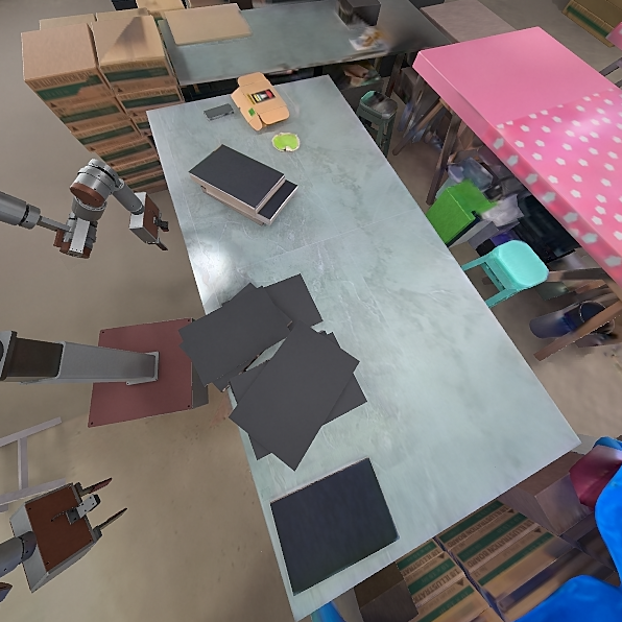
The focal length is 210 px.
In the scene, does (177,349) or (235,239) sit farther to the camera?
(177,349)

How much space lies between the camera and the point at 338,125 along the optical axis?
1320 millimetres

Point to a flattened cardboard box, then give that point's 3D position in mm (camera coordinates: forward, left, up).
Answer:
(250,98), at (1225, 355, 1251)

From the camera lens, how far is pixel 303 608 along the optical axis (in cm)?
68.2

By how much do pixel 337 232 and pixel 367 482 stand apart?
1.063 m

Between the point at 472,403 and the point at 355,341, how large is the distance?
525mm

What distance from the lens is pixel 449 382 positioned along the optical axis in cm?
91.3

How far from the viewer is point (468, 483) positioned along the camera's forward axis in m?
0.812

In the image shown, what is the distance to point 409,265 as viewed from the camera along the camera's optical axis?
1063 millimetres

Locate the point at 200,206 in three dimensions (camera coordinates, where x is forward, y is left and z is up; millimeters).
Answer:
(1079, 568, 542)

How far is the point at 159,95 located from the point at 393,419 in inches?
95.93

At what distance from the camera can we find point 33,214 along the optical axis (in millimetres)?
634

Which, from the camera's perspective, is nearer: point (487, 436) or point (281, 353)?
point (281, 353)

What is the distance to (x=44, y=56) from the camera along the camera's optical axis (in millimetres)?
1228

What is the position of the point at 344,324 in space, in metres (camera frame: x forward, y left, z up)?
(0.953, -0.147, -0.055)

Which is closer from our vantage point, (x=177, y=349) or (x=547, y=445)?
(x=547, y=445)

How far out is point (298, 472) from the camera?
0.782 metres

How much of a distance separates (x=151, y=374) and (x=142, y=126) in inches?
71.11
